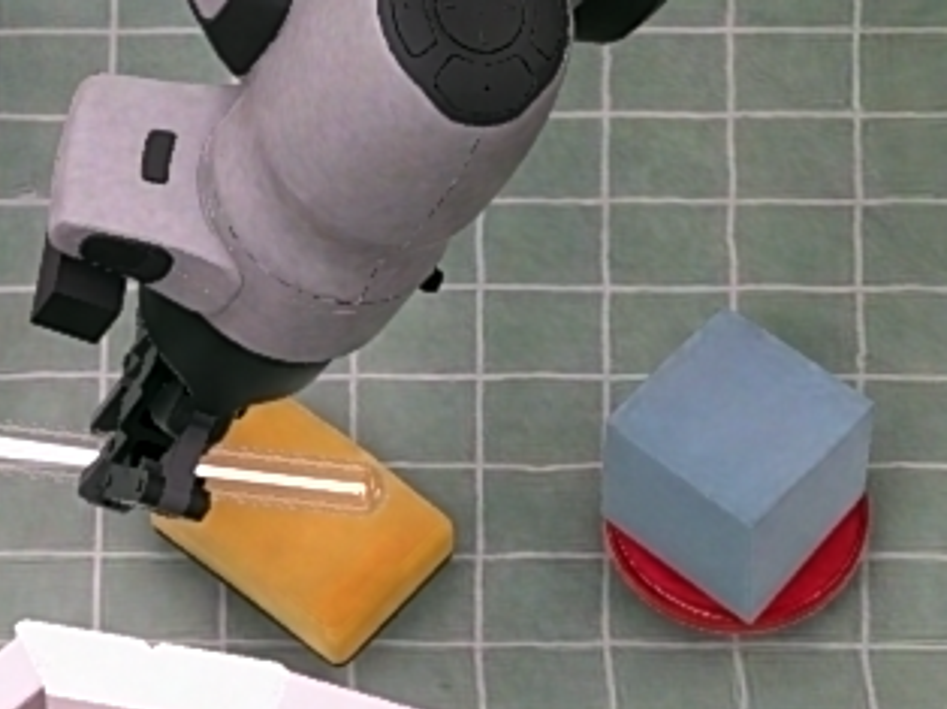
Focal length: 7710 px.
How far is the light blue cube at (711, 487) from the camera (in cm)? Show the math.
Real size ≈ 9.5 cm
Opposite edges: (659, 558), (808, 357)
Size in the image = √((808 - 659)² + (558 - 357)²) = 250 px
Distance = focal length · real size / size in the image = 7710 · 9.5 / 250 = 293.0 cm
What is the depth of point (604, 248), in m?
2.940
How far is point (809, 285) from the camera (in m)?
2.927
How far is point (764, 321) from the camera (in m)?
2.920
